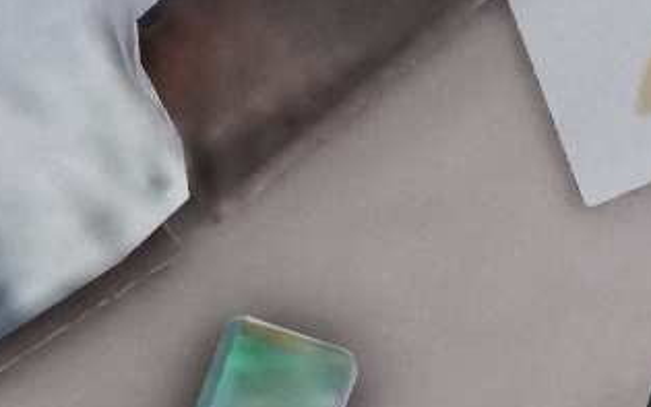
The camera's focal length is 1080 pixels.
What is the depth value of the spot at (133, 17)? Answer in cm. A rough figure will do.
19 cm.

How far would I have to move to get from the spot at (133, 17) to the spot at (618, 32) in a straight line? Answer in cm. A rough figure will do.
9 cm.

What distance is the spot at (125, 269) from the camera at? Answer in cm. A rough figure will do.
21 cm.

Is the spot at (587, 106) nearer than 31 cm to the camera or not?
Yes.

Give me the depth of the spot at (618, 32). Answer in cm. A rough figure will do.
21 cm.

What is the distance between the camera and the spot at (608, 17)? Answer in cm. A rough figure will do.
21 cm.

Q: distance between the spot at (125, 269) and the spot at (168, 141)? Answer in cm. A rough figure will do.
3 cm.

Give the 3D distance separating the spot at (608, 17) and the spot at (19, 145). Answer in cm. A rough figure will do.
11 cm.

